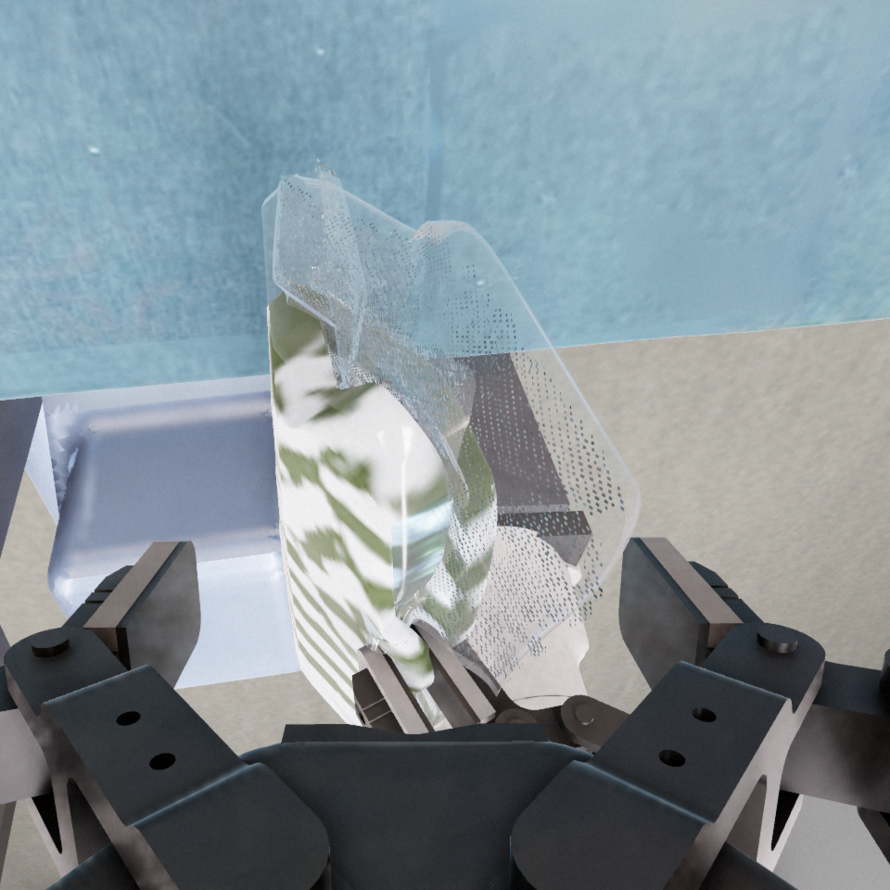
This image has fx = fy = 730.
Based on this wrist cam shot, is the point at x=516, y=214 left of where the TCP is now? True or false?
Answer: false
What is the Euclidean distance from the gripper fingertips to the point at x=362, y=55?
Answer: ~29 cm
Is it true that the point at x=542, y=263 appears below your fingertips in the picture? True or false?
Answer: false
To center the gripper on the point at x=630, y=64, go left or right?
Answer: right
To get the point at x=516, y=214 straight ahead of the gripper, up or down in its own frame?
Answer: up
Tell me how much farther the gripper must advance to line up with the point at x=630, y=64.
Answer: ~27 cm
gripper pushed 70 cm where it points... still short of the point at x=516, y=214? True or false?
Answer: false
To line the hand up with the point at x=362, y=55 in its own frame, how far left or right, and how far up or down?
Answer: left: 2 cm, then up: 15 cm
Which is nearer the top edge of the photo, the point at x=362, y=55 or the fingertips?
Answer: the point at x=362, y=55
